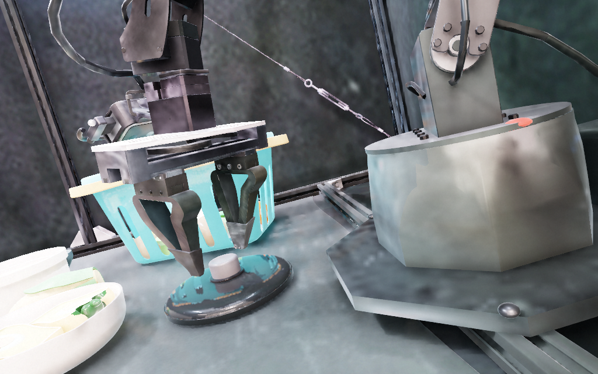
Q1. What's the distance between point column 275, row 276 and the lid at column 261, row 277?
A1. 11 mm.

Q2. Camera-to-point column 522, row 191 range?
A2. 181 mm.

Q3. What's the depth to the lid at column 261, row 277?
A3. 295 mm.

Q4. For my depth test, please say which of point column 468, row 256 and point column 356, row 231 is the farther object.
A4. Point column 356, row 231.

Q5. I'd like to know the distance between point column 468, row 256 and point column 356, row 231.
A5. 124 mm.

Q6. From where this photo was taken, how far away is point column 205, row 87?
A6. 284 mm.

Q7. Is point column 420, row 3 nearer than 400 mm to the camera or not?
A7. No.

